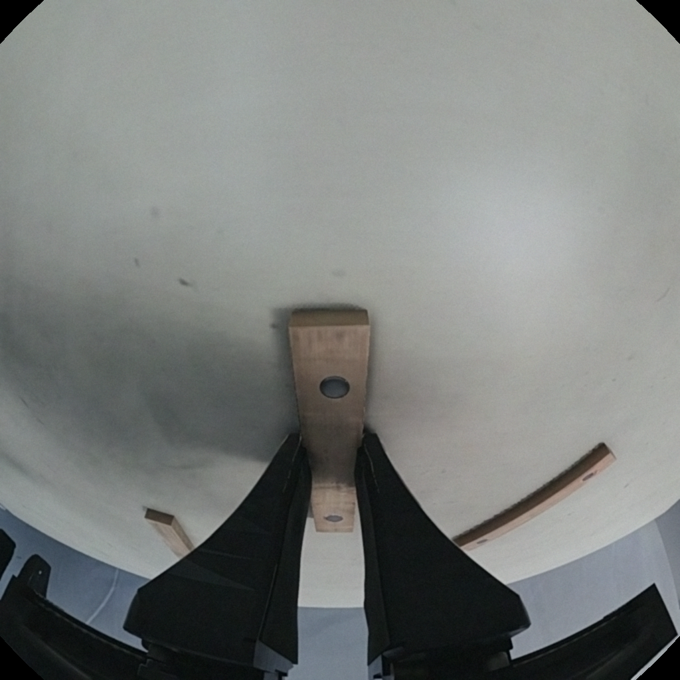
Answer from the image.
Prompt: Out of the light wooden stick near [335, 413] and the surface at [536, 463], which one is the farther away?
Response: That's the surface at [536, 463].

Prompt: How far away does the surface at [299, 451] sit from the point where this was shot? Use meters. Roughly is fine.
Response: Looks like 0.08 m.

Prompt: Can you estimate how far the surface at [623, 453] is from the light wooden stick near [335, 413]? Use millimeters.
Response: Around 181 mm.

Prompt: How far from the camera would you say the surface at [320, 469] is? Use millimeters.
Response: Around 93 mm.

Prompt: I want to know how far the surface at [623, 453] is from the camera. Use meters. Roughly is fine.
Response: Roughly 0.12 m from the viewpoint.

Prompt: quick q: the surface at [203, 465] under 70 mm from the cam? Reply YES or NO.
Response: NO

